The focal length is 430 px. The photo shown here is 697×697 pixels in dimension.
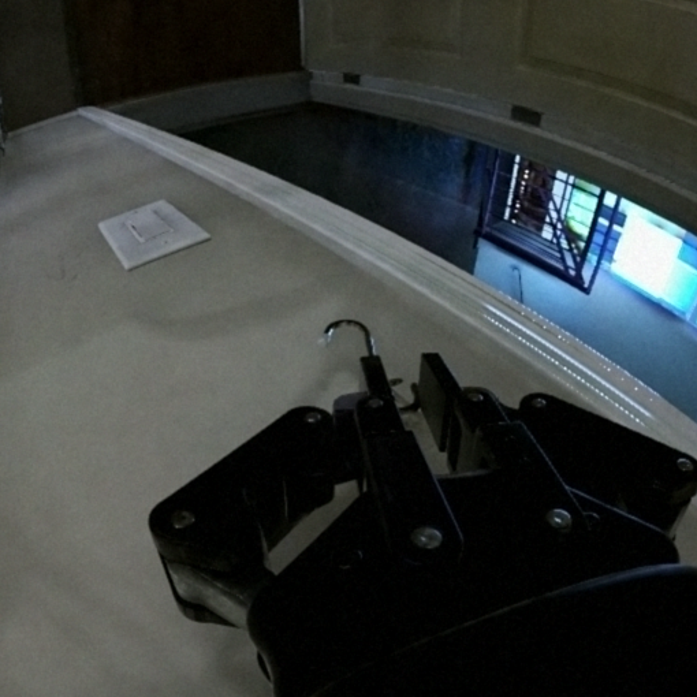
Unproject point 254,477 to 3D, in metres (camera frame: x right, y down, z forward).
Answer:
(-0.020, 0.028, 0.091)

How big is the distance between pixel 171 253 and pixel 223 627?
0.949 ft

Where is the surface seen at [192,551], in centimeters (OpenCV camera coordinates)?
(-2.8, 3.7, 7.0)

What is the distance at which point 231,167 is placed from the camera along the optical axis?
479mm

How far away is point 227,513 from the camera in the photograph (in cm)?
7.8

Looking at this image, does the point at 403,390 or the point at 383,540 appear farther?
the point at 403,390

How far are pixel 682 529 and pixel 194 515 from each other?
22.2cm

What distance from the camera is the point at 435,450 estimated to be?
7.87 inches

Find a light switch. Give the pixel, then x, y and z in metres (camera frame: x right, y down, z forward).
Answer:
(192, 235), at (-0.133, -0.096, 0.345)

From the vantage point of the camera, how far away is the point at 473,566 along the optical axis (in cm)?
6.8

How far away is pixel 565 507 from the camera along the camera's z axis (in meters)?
0.072

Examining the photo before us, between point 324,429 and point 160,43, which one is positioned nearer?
point 324,429

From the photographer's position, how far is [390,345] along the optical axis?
0.840ft

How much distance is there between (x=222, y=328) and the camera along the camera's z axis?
26.3 cm

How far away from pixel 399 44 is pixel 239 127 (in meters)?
0.778

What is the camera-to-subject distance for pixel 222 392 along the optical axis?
0.223 m

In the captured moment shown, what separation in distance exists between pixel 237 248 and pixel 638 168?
3.404ft

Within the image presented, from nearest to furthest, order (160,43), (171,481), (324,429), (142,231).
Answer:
1. (324,429)
2. (171,481)
3. (142,231)
4. (160,43)
